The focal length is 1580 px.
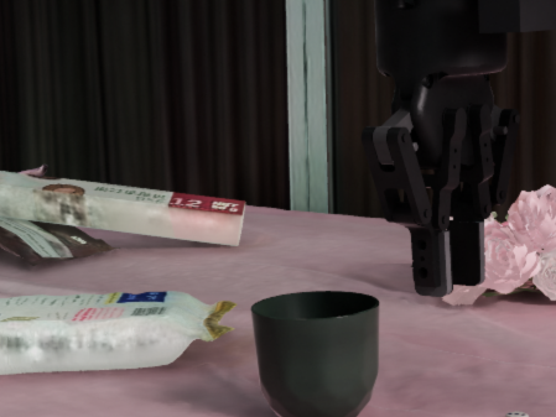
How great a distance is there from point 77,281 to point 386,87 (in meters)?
0.442

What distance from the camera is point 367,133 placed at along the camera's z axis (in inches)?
33.71

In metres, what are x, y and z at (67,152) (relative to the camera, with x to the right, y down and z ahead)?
(-0.279, -0.075, 2.131)

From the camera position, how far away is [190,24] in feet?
6.099

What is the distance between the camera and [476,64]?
2.830ft

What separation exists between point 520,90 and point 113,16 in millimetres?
624

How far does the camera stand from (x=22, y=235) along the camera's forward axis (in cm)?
148.7

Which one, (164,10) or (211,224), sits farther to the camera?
(164,10)

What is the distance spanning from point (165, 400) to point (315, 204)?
0.720 meters

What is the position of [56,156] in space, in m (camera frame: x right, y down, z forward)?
(-0.298, -0.070, 2.158)

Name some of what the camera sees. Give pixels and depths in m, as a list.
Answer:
- pink artificial flower bouquet (534, 228): 1.200 m

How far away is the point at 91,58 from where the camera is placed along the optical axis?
6.744ft

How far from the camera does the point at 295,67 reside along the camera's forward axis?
1.693 m

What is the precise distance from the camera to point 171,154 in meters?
1.920

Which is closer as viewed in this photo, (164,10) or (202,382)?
(202,382)

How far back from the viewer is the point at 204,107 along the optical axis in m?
1.848

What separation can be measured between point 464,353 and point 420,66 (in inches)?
11.22
